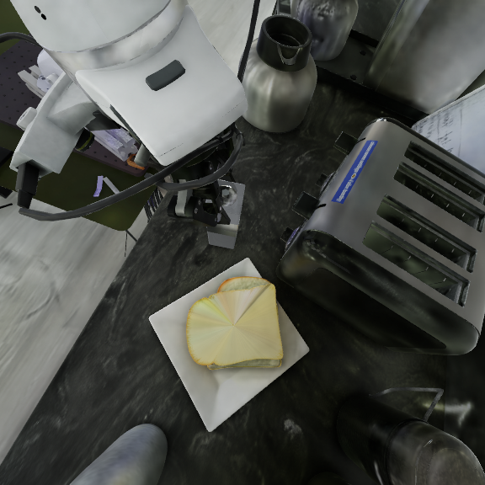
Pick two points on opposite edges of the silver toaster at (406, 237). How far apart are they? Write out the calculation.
True size ~ 29.8 cm
Endpoints: (353, 327), (456, 156)
Size in pixels = sqrt((456 - 353)**2 + (327 - 156)**2) = 200 px
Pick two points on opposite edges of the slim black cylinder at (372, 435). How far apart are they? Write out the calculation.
True size ~ 8.9 cm
Endpoints: (355, 462), (392, 406)
Size in pixels = sqrt((392 - 355)**2 + (462 - 406)**2) = 67 px
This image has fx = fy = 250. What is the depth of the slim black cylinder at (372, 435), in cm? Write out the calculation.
Depth = focal length * true size / size in pixels = 250 * 8.9 / 67 = 33.2 cm
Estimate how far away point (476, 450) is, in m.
0.361
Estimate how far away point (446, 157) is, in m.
0.374
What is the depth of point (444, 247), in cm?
35.5
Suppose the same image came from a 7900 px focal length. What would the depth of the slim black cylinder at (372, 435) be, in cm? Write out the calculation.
Depth = focal length * true size / size in pixels = 7900 * 8.9 / 67 = 1049.4 cm
